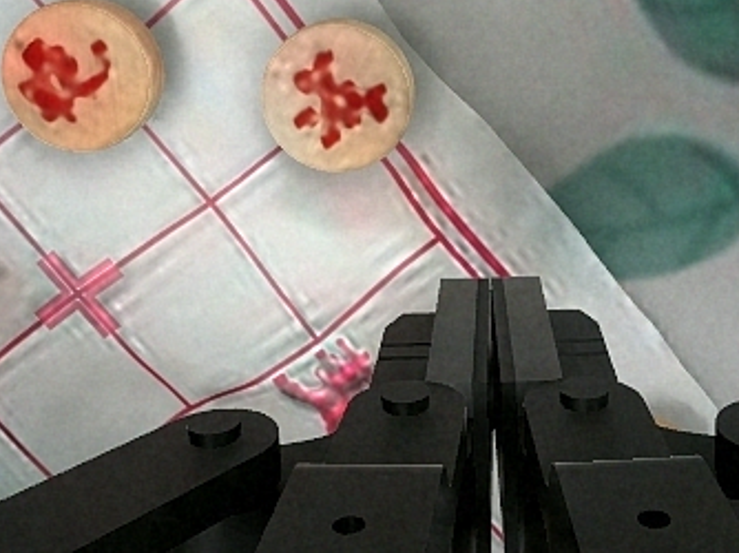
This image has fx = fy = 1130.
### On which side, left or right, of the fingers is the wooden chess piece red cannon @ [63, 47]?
Left!

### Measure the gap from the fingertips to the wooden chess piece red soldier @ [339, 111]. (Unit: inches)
Close to 2.1 in.

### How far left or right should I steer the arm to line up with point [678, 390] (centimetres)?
That's 3.4 cm right.

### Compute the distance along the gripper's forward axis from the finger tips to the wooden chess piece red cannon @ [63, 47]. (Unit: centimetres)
About 3.7 cm, forward only.

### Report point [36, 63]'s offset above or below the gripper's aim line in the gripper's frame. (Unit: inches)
It's 1.4 in up in the gripper's frame.

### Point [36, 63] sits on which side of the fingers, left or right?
Easy: left.

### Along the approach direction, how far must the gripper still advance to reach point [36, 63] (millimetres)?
Around 37 mm to go.

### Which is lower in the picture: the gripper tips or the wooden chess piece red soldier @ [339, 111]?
In the picture, the gripper tips appear lower than the wooden chess piece red soldier @ [339, 111].

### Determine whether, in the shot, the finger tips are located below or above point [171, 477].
In the shot, the finger tips are above point [171, 477].

